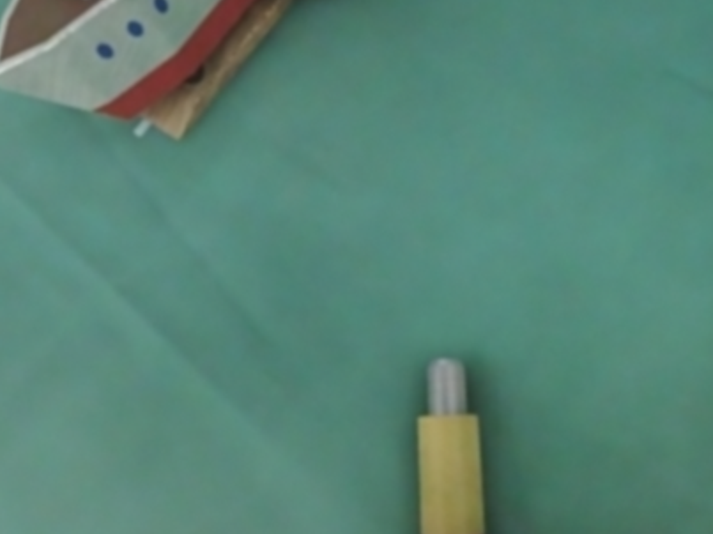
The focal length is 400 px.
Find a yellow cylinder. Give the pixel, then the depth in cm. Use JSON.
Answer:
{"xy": [459, 511], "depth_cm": 11.1}

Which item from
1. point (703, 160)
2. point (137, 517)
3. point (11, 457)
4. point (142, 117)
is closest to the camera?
point (703, 160)

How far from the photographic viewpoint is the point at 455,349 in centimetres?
15.6

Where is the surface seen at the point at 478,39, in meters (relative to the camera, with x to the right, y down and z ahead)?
(0.068, -0.105, 0.216)

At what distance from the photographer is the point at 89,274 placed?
23.6 centimetres

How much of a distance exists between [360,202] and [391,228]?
2.1cm

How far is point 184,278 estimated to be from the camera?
0.708 feet

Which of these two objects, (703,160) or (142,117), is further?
(142,117)

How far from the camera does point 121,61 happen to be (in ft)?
0.744

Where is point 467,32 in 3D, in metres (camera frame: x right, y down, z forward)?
(0.063, -0.109, 0.220)

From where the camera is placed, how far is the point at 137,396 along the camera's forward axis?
0.198 m

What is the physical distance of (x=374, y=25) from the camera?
24.2 centimetres

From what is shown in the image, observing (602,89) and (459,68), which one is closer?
(602,89)

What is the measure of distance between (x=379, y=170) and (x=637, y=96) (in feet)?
0.396

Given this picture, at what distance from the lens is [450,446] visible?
0.121 meters

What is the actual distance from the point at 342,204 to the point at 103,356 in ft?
0.437

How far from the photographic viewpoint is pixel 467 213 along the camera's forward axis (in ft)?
0.590

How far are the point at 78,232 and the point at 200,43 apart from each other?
0.367ft
